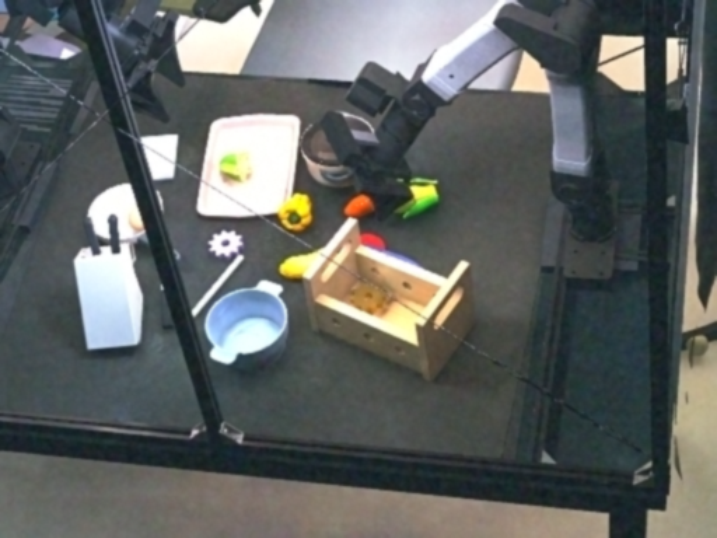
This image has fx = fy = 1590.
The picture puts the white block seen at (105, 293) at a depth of 7.5 feet.
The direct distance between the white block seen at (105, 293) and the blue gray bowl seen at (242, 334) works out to 0.7 feet.
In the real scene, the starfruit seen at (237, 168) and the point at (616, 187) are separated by 1.9 feet, point to point.
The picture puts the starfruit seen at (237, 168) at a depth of 8.2 feet.
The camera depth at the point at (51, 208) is 8.3 feet.
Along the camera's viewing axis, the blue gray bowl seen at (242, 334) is 7.6 feet out.
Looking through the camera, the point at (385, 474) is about 7.0 feet away.
